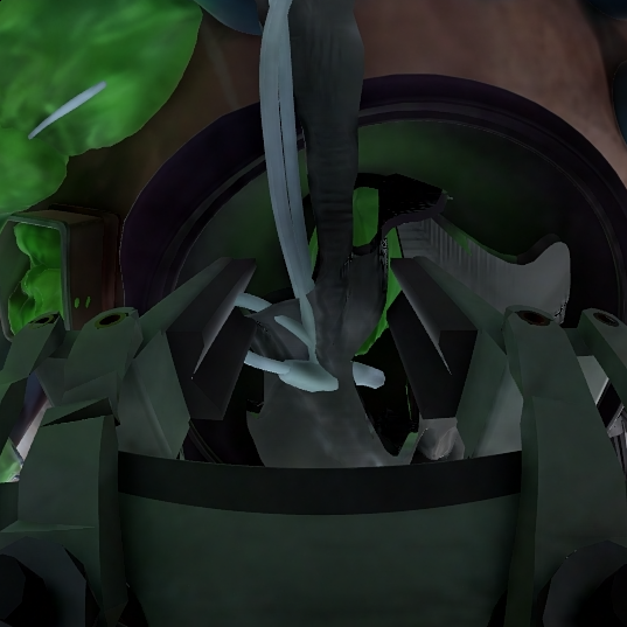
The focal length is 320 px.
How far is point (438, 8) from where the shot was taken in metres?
0.257

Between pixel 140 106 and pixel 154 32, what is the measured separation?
8.3 cm

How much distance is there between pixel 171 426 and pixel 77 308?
1.358 ft

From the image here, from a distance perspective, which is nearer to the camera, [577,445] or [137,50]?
[577,445]

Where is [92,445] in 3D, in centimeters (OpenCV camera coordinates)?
(-2.0, 1.1, 2.3)

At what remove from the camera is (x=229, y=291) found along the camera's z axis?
73 mm

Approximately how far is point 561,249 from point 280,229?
0.308 ft

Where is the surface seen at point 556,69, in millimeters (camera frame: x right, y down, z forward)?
(331, -354, 269)

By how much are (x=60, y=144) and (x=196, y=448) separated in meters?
0.319

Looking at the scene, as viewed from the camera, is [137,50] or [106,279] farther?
[106,279]

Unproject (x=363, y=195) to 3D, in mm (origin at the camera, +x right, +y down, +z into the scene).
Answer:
(42, -102, 263)

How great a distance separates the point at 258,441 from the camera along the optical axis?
12.1cm

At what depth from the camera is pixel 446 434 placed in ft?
0.345

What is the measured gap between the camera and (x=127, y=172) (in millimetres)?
360

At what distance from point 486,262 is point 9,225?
530 mm

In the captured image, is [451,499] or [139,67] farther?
[139,67]

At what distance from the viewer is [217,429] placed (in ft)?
0.574

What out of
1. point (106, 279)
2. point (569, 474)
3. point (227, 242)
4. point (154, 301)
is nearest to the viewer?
point (569, 474)

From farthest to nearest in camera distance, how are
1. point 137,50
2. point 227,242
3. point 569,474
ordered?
point 137,50 → point 227,242 → point 569,474

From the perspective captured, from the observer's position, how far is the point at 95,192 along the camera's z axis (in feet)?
1.213

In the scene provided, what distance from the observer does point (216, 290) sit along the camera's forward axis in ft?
0.243

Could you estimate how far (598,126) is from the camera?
29.3 centimetres

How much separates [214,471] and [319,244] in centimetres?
6.5
